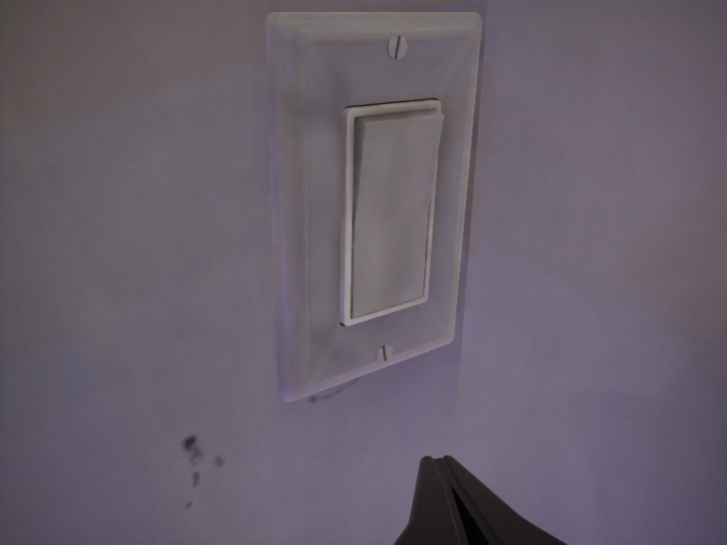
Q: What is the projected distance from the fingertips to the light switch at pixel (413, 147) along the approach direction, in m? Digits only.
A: 0.093
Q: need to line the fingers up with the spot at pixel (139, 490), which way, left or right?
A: left
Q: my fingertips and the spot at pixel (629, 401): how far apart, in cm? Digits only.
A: 9.3
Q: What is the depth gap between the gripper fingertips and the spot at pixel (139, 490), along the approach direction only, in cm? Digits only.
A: 3.0
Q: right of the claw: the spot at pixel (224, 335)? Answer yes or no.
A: No
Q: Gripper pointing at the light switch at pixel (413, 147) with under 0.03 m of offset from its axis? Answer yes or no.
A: Yes
